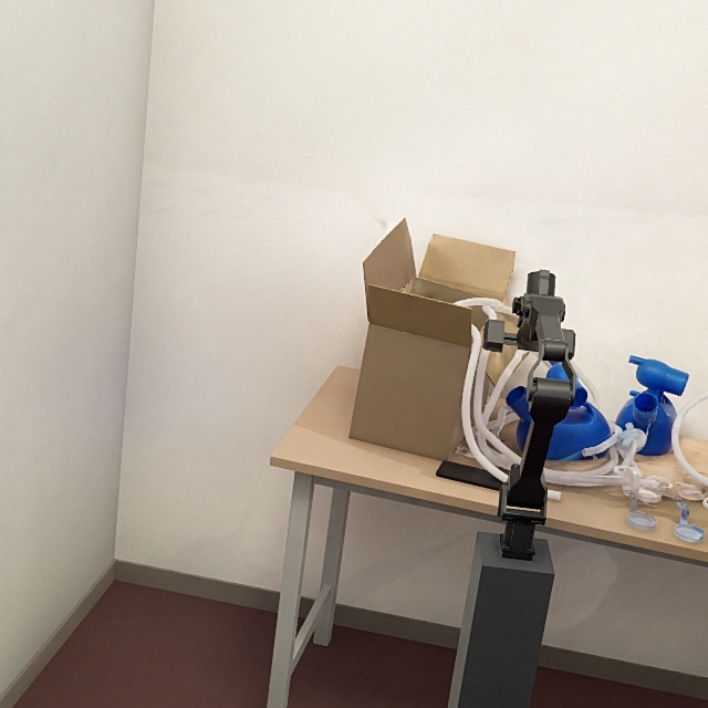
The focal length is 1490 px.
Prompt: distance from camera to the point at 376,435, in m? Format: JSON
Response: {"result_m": 3.27}

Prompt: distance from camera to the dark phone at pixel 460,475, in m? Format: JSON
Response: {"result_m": 3.16}

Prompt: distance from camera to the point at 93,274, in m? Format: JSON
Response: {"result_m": 3.46}

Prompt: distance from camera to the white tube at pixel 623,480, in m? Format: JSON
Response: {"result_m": 3.13}

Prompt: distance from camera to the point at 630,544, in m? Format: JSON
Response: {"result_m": 3.02}

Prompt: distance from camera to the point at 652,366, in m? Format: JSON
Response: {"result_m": 3.42}

